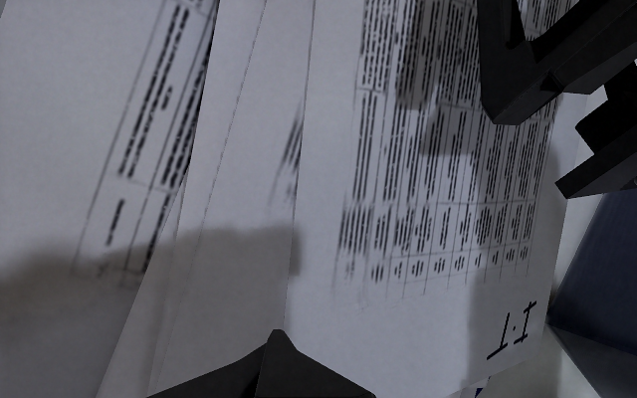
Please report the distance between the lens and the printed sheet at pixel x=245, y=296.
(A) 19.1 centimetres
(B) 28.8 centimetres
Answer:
A
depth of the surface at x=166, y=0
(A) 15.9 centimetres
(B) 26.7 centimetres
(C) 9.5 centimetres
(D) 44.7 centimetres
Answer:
A
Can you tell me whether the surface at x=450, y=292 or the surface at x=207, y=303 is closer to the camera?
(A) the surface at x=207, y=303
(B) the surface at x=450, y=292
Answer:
A
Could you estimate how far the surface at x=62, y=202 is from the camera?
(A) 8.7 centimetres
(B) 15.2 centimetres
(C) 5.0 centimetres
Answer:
B
